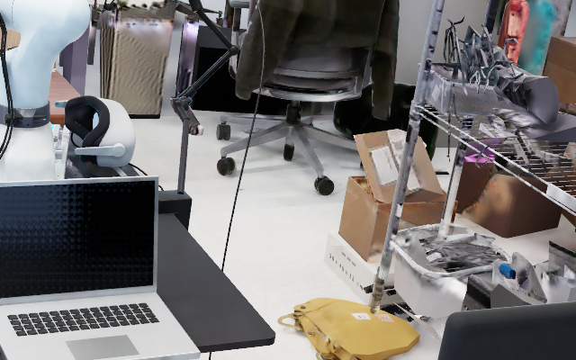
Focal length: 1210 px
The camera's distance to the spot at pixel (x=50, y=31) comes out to 2.29 metres.
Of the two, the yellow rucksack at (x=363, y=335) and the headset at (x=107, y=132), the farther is the yellow rucksack.
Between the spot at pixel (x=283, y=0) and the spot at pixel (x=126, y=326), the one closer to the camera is the spot at pixel (x=126, y=326).
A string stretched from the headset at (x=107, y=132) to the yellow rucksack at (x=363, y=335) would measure 1.37 metres.
